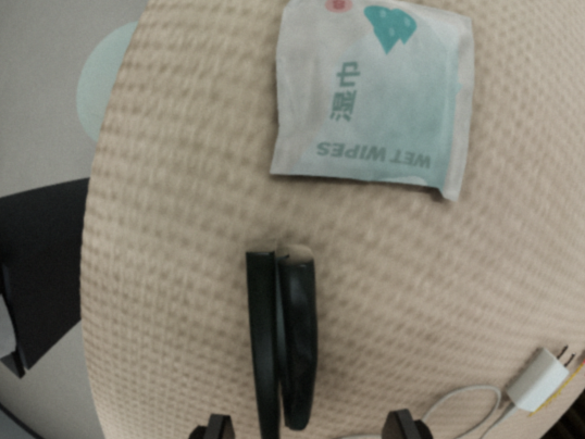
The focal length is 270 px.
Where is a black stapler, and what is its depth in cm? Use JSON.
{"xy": [281, 309], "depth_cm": 11.2}
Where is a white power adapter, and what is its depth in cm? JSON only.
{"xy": [547, 374], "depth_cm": 13.3}
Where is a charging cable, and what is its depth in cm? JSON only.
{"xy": [475, 387], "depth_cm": 15.9}
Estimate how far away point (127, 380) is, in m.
0.163
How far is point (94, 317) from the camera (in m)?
0.146
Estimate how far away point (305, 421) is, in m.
0.125
